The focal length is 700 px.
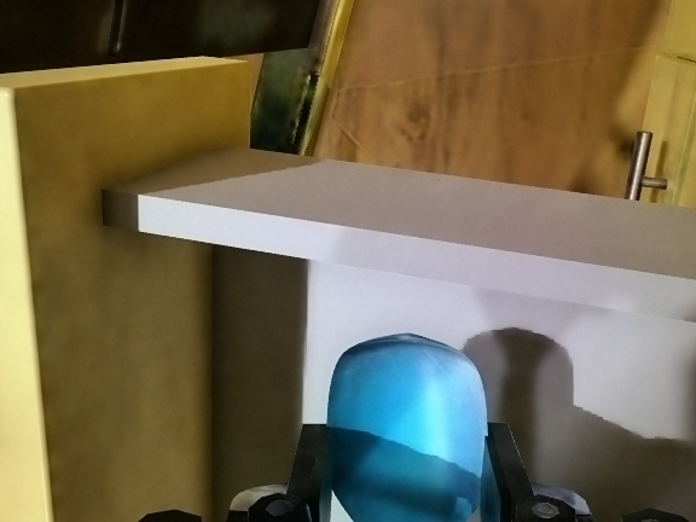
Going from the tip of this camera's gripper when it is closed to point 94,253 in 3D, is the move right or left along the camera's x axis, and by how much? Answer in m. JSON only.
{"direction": "left", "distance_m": 0.076}

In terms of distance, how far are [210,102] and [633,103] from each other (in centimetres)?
75.8

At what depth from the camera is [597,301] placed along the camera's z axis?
143mm

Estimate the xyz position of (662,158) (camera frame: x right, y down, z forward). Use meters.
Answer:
(0.263, -0.085, 0.573)

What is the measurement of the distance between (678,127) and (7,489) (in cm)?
50.7

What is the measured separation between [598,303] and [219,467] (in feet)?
0.55

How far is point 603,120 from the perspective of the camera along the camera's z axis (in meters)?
0.86

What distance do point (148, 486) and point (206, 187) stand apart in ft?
0.32

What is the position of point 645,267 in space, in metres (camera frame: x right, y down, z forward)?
(0.061, 0.001, 0.141)

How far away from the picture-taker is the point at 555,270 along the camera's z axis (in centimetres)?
14.4

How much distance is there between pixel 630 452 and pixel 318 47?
0.74 m

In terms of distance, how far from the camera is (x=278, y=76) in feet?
2.93

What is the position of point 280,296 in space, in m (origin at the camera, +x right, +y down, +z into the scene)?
(-0.022, 0.012, 0.229)

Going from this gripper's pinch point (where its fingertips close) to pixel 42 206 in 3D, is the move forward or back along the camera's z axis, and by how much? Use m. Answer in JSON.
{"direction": "back", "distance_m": 0.031}

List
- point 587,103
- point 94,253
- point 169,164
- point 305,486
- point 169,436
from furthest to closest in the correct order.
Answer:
1. point 587,103
2. point 169,436
3. point 169,164
4. point 94,253
5. point 305,486

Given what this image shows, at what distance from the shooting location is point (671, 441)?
0.678ft

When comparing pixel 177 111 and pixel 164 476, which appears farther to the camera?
pixel 164 476

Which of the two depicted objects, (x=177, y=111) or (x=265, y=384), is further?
(x=265, y=384)

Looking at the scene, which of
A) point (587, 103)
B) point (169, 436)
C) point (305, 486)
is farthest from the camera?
point (587, 103)

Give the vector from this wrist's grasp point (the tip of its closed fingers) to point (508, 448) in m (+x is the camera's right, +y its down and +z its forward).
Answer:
(0.022, -0.007, -0.020)

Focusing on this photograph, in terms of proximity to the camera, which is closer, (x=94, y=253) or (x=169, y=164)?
(x=94, y=253)

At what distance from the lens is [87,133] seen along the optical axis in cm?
16.2

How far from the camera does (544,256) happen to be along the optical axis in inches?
5.65

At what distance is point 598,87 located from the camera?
853 millimetres

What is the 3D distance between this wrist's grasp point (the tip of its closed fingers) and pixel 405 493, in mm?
12

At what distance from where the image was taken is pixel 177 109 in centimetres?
19.7

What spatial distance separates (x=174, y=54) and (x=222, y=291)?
1.275 ft
